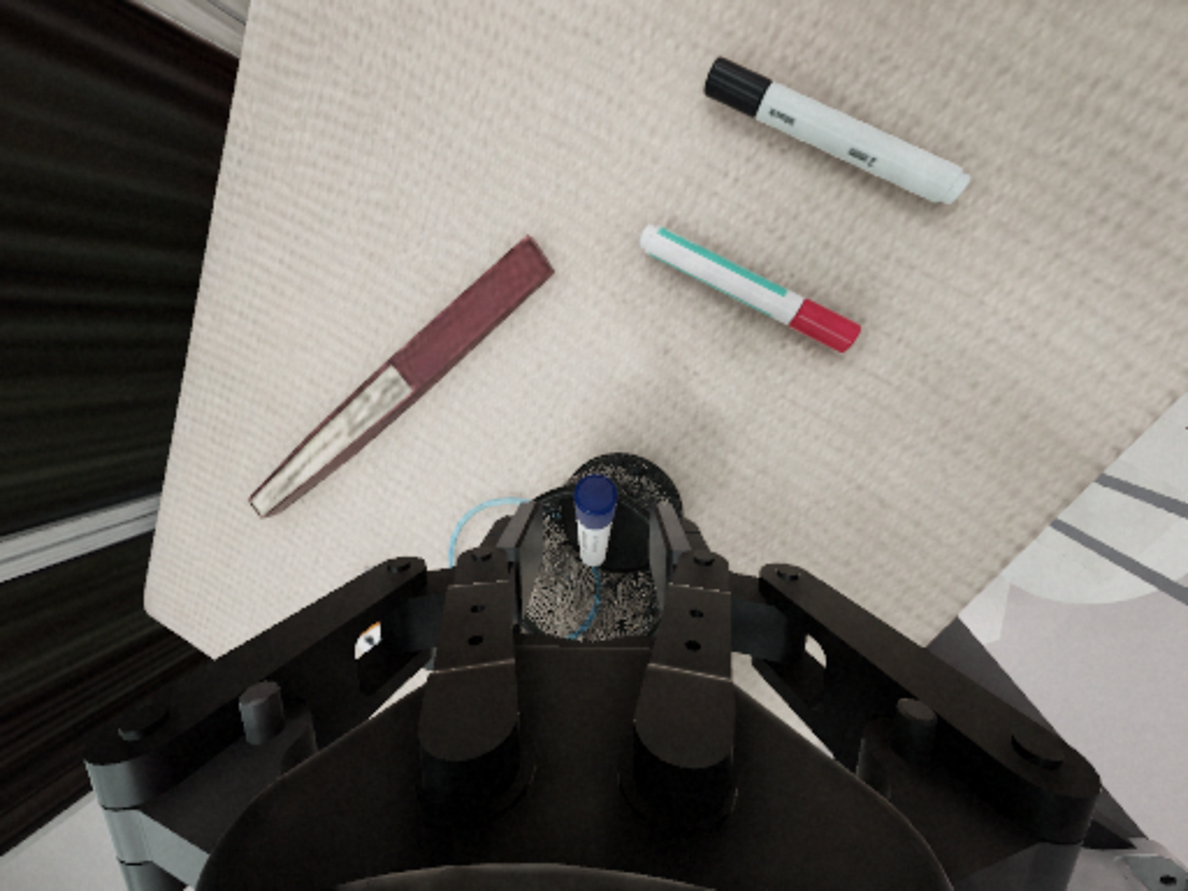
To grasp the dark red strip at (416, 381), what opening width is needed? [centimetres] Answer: The dark red strip at (416, 381): about 4 centimetres.
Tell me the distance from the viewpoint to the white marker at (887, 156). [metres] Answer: Around 0.23 metres.
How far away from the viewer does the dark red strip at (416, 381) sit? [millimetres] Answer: Approximately 330 millimetres.
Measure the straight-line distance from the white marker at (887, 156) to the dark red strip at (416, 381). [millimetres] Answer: Straight line: 310 millimetres.
